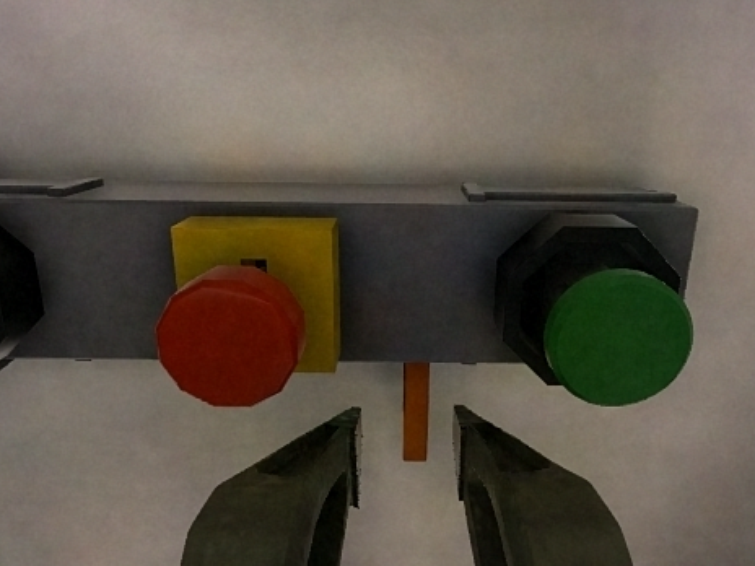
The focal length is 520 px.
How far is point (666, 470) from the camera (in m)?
0.205
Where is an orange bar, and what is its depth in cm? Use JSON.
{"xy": [410, 370], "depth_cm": 15.8}
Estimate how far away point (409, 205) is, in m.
0.140
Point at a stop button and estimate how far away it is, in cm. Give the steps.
Position in the image: (259, 322)
Endpoints: (171, 378), (294, 297)
Apparent size = sqrt((294 - 171)^2 + (378 - 297)^2) = 147 px
True size ≈ 3.1 cm
Depth = focal length * true size / apparent size = 520 * 3.1 / 147 = 11.0 cm
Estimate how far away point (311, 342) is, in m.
0.136
